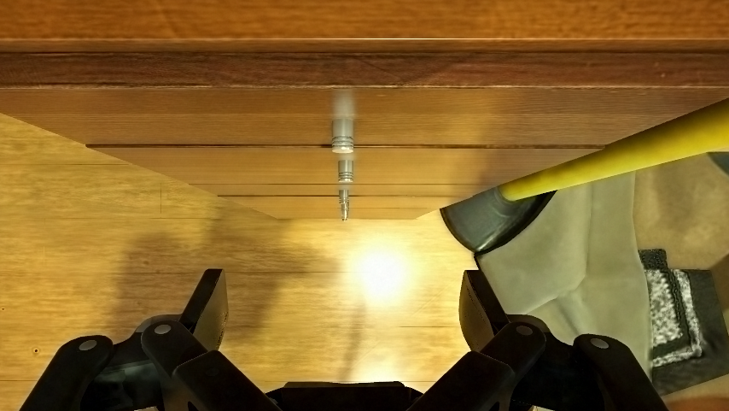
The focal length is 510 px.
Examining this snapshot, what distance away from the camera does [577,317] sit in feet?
4.121

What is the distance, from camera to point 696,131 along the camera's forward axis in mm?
567

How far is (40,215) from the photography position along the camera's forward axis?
4.206 feet

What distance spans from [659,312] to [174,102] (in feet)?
4.544

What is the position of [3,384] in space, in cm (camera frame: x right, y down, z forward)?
(-91.2, 45.1, 124.8)

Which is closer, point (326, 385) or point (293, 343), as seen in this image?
point (326, 385)

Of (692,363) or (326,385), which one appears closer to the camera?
(326,385)

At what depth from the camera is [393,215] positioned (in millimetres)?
1164

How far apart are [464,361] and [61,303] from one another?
1410 millimetres

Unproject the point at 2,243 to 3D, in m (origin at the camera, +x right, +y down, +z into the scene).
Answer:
(-0.925, 0.099, 1.274)

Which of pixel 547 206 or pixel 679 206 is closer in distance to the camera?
pixel 547 206

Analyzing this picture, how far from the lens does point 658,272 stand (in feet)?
4.293

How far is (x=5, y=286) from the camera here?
126.6 cm

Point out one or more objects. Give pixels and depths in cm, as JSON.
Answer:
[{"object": "wooden drawer", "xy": [506, 87], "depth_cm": 22.1}]

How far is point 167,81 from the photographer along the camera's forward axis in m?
0.217

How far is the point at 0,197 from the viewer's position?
128.2 centimetres

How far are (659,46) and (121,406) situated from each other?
239mm

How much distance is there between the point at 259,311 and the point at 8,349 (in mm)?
643
